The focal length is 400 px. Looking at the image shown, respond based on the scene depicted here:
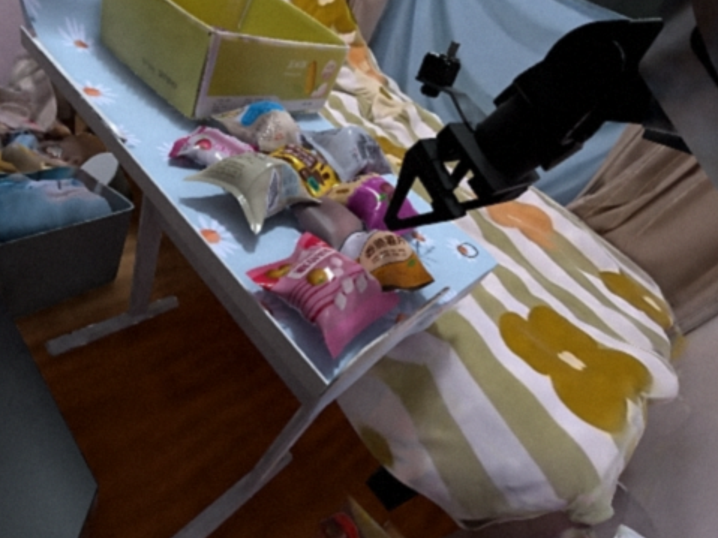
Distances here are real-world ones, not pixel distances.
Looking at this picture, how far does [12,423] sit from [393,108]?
1.387 meters

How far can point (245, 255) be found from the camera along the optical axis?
39.6 centimetres

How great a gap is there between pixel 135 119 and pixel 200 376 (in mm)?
795

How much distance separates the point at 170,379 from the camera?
1.028 meters

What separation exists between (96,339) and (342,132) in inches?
35.40

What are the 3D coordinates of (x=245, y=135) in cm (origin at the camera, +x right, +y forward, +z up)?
(-16.2, 53.1, 18.9)

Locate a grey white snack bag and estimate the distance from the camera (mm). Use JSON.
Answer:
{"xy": [335, 149], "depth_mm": 543}

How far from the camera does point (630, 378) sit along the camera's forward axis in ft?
2.782

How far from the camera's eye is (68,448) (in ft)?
2.041

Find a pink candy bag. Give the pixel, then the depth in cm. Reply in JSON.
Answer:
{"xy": [332, 285], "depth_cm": 34.6}

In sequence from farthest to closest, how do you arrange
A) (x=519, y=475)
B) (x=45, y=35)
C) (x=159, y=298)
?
(x=159, y=298) > (x=519, y=475) > (x=45, y=35)

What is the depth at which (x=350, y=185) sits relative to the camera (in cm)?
49.8

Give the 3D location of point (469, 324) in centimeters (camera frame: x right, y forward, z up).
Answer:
(20.8, 80.0, -10.4)

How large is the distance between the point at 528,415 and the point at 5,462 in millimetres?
849

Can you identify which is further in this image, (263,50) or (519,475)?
(519,475)

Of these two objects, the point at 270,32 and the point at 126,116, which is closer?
the point at 126,116

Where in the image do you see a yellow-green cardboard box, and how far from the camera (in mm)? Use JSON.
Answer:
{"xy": [134, 9], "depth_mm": 486}

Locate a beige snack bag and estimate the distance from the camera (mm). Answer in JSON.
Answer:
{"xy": [251, 177], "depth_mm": 398}

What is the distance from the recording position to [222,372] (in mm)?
1115

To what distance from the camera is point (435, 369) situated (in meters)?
0.721

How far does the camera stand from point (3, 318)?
27.54 inches
